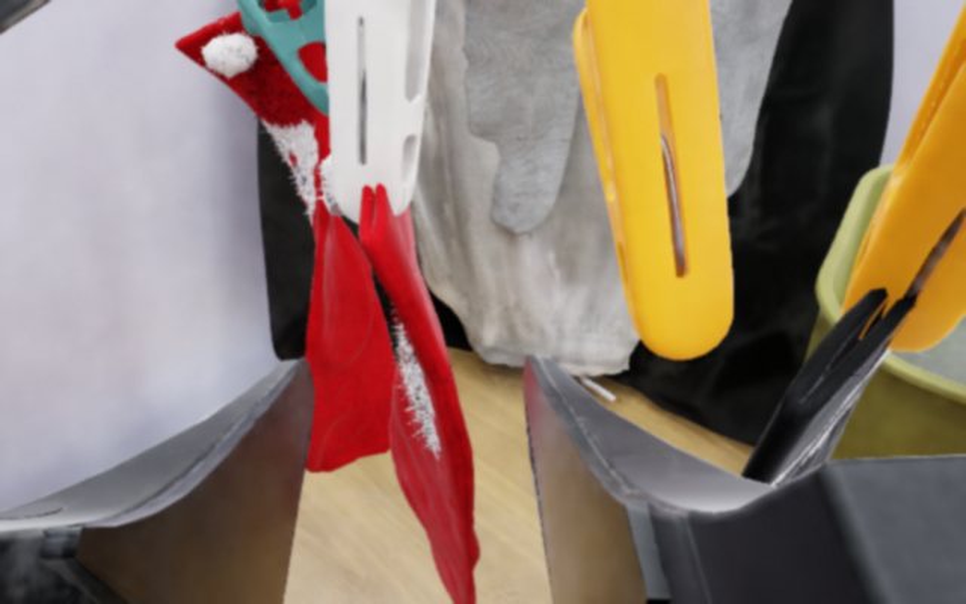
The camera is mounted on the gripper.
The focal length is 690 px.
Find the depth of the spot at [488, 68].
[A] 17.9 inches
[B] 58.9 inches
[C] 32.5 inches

[A]

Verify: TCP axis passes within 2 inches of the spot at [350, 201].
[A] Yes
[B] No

[A]

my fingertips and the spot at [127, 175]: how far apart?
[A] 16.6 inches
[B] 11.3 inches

[A]

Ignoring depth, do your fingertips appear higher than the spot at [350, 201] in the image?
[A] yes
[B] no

[B]

